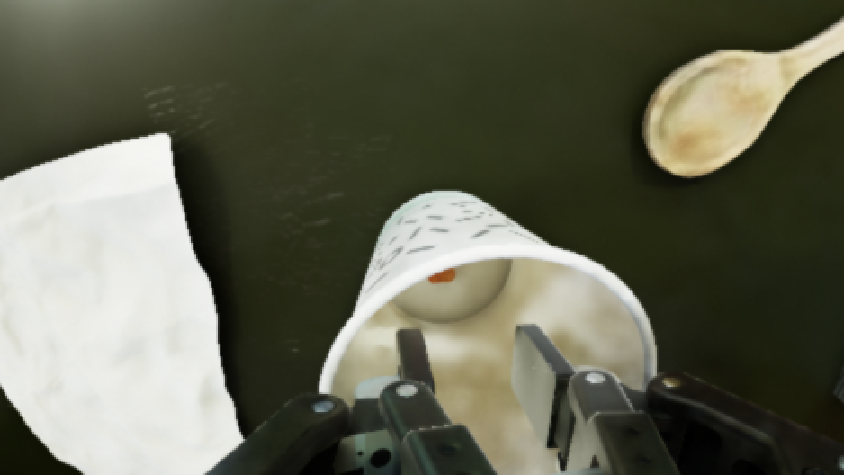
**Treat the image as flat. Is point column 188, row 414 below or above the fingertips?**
below

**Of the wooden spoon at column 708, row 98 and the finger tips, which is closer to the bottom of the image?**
the finger tips

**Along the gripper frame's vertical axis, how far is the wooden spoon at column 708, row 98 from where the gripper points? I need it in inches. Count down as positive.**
-3.4

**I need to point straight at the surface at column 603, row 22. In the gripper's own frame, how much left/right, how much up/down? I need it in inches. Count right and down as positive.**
2.8, -4.5

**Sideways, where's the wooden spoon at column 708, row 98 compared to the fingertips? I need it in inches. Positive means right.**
4.8

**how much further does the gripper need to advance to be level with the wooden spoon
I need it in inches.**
2.4

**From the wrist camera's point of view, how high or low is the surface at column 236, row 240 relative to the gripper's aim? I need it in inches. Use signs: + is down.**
-0.7

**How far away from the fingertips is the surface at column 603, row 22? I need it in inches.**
5.9

